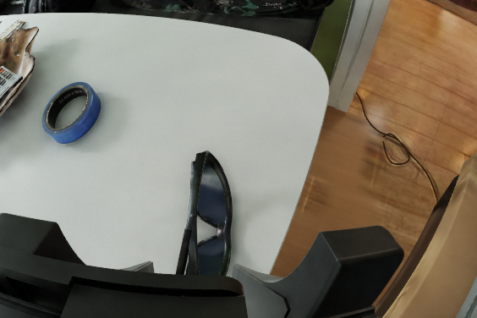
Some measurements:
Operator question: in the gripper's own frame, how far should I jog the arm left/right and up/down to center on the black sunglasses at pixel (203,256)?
Right: 0.5 cm, down: 6.6 cm
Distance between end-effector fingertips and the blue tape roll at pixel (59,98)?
34.3 cm
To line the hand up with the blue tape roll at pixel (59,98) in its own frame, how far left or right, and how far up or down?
Left: 21.9 cm, up: 5.5 cm
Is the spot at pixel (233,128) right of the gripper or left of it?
Right
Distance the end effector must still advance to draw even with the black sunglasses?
7.0 cm
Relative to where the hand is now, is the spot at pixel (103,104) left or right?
Left
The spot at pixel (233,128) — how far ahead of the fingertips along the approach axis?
18.3 cm
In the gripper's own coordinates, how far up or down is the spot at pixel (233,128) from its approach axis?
Up: 2.5 cm
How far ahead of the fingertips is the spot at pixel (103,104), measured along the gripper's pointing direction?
25.2 cm
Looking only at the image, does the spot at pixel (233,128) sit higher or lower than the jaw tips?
Higher
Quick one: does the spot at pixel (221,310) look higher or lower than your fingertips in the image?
Lower
